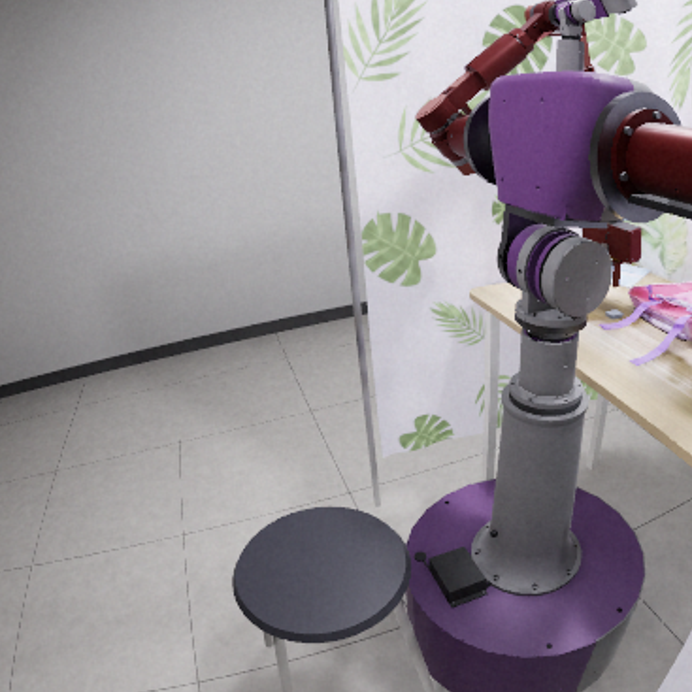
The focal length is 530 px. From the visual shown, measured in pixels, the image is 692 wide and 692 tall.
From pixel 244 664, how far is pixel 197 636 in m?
0.177

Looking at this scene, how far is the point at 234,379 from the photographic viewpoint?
8.821ft

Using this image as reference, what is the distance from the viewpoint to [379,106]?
1169 mm

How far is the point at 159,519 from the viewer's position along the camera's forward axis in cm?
175.0

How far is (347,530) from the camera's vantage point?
3.334 ft

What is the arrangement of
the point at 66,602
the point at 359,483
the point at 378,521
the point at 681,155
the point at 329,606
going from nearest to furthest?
the point at 681,155 < the point at 329,606 < the point at 378,521 < the point at 66,602 < the point at 359,483

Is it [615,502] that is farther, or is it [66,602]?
[615,502]

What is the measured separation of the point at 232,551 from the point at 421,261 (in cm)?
106.7

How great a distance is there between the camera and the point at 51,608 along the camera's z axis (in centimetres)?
137.1

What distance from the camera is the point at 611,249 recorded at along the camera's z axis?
1.137m

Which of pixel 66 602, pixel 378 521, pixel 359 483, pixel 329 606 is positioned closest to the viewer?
pixel 329 606

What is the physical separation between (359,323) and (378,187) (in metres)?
0.377

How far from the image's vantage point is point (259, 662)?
1.190 m

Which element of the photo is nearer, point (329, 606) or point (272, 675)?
point (329, 606)

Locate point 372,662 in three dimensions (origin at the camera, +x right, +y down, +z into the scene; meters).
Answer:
(0.056, 0.796, 1.163)

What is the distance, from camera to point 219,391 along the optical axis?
2593 mm

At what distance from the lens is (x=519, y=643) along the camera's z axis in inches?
33.91

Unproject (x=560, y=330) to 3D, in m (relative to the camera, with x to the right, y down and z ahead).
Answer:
(0.336, -0.026, 0.780)

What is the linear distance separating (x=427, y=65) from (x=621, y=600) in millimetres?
1301

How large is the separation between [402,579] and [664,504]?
1.151 meters

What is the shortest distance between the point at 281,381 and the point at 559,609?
74.36 inches

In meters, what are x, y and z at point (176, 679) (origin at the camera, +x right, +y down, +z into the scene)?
(-0.462, 0.864, 1.145)
